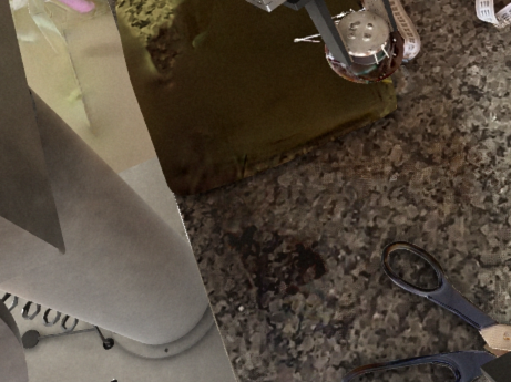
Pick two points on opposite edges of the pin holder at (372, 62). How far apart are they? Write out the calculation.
Actual size ≈ 6.4 cm
Opposite edges: (355, 81), (374, 13)
Size in pixels = √((374 - 355)² + (81 - 13)²) = 71 px
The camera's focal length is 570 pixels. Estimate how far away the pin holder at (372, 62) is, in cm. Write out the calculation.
Distance = focal length × actual size / size in pixels = 570 × 6.4 / 71 = 51.4 cm
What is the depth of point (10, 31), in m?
0.437
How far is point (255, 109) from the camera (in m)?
0.566
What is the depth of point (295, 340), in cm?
46.7
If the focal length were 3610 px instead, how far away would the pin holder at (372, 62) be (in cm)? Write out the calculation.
Distance = focal length × actual size / size in pixels = 3610 × 6.4 / 71 = 325.4 cm
